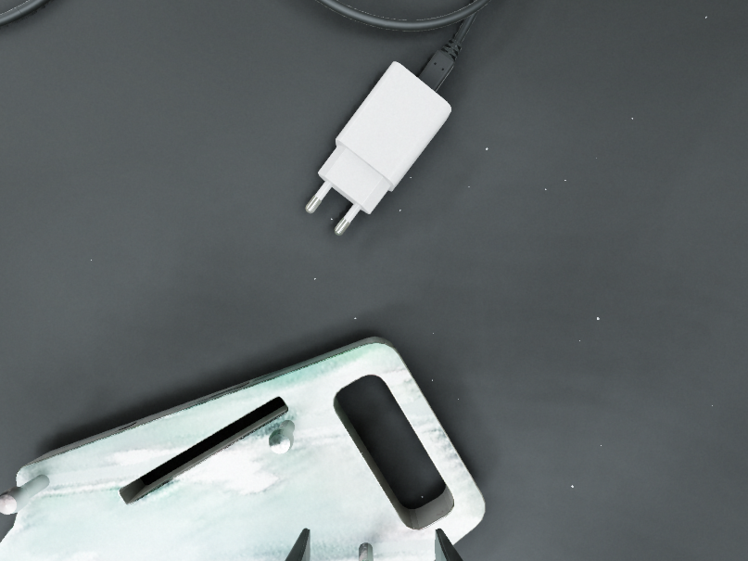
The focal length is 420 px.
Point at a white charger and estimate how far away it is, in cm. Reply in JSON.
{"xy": [386, 114], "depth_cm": 21.0}
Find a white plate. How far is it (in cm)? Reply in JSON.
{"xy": [109, 545], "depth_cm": 22.6}
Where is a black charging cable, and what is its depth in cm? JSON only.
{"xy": [468, 13], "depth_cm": 21.3}
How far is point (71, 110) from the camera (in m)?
0.230
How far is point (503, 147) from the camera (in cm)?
23.4
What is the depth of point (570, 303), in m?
0.241
